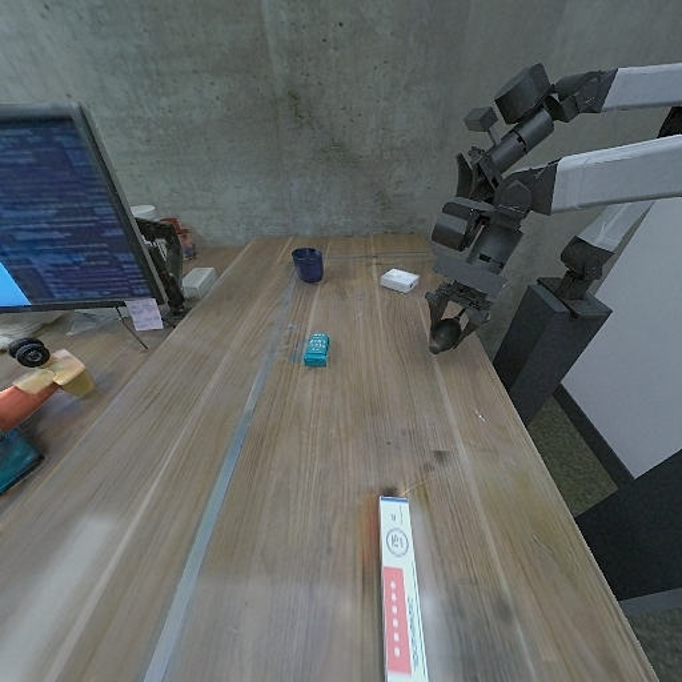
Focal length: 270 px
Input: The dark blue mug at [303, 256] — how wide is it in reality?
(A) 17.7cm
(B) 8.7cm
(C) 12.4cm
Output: (B)
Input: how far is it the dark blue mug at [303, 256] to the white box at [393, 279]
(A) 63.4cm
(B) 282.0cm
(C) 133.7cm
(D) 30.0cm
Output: (D)
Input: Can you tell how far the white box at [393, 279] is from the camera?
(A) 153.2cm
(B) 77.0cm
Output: (B)
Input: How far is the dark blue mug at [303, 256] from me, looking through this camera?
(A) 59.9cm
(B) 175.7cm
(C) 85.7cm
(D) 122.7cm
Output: (C)
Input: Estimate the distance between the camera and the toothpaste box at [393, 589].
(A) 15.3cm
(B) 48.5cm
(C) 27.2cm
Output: (C)
